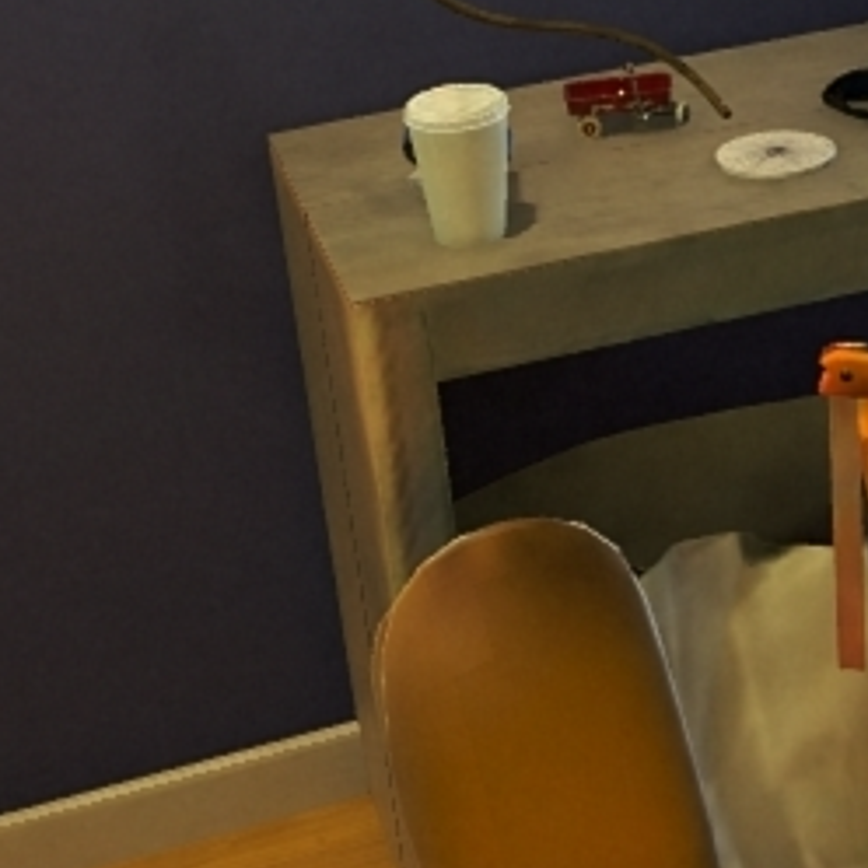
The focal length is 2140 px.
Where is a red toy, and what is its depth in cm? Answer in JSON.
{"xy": [631, 89], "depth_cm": 200.0}
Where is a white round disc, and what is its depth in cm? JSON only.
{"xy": [743, 155], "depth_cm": 186.7}
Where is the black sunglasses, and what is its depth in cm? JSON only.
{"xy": [859, 85], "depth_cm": 198.3}
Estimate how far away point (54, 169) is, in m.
2.026
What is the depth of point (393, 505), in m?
1.736
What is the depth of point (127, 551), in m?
2.161
